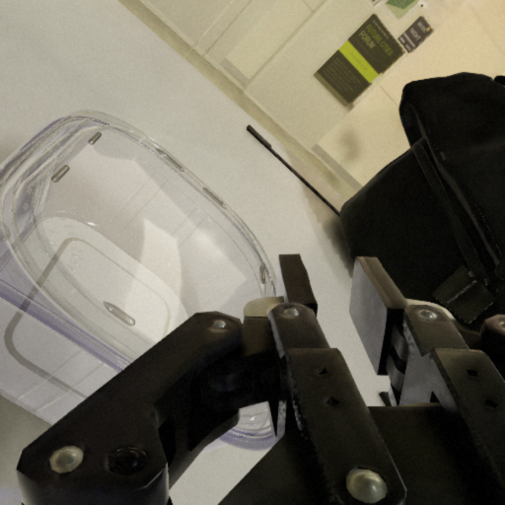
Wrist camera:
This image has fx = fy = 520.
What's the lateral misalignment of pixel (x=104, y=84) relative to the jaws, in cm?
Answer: Compared with the fingertips, pixel (x=104, y=84) sits off to the side by 15.1 cm to the left.
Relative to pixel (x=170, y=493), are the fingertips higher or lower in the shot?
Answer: In the shot, the fingertips appear higher than pixel (x=170, y=493).
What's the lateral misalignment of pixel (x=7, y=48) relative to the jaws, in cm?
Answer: Compared with the fingertips, pixel (x=7, y=48) sits off to the side by 20.1 cm to the left.
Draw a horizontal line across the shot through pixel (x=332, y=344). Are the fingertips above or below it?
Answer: The fingertips appear above pixel (x=332, y=344) in the shot.
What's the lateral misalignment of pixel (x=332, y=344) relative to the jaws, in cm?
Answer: Compared with the fingertips, pixel (x=332, y=344) sits off to the side by 6.2 cm to the right.
